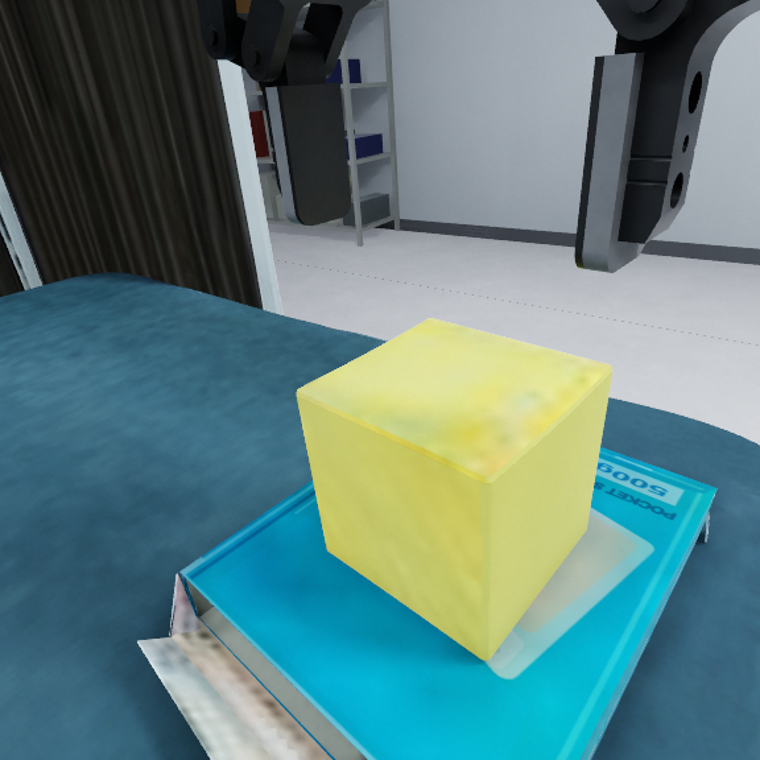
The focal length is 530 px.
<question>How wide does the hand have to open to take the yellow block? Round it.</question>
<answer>10 cm</answer>
